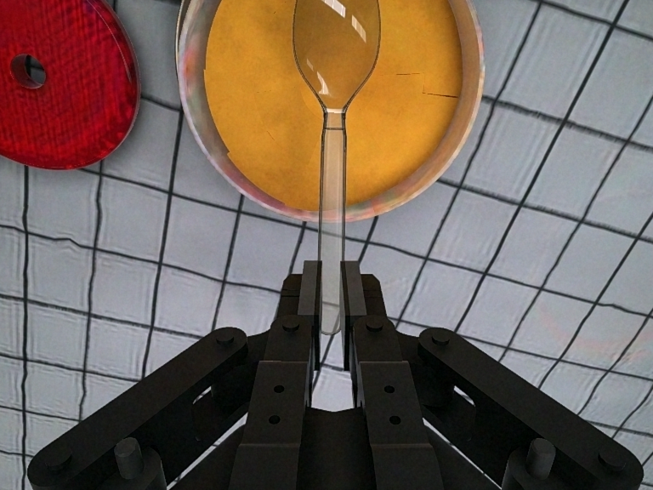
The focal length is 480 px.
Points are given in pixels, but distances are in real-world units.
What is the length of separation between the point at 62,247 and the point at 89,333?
6.3 cm

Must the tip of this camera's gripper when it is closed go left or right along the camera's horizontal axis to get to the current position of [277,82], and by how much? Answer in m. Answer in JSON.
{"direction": "left", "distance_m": 0.021}

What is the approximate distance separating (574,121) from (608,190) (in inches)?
1.91

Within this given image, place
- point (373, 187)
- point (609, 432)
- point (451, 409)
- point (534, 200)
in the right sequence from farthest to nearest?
point (609, 432), point (534, 200), point (373, 187), point (451, 409)

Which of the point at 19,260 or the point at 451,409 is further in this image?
the point at 19,260

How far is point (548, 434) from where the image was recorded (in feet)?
0.35

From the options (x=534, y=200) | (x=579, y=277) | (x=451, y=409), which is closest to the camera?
(x=451, y=409)

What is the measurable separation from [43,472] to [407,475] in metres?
0.07

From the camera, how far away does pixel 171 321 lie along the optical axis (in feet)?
1.01

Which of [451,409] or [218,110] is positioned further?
[218,110]

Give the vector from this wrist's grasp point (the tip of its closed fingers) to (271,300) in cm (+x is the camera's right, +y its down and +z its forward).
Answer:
(-3.6, 1.7, 12.3)

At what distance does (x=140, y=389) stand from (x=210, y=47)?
0.13 metres

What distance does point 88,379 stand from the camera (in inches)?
12.93

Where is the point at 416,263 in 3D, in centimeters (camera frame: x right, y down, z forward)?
(5.4, 1.1, 29.2)

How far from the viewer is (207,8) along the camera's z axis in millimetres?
182

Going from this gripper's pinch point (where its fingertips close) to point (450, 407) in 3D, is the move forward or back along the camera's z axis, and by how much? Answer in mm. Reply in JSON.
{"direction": "back", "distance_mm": 40}

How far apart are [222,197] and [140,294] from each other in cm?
8.5

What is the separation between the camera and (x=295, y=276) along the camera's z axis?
0.574ft

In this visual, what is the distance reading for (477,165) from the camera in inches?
10.37

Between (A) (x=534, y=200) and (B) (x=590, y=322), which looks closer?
(A) (x=534, y=200)

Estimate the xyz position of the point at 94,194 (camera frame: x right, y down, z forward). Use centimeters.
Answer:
(-12.8, -2.8, 26.7)

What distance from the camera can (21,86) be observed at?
0.23 meters

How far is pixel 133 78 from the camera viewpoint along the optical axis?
22.9cm

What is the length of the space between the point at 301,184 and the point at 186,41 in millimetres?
71

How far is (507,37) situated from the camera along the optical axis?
233mm

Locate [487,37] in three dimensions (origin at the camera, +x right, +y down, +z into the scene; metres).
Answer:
(0.078, -0.100, 0.233)

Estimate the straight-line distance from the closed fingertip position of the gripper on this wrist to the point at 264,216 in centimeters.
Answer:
10.8
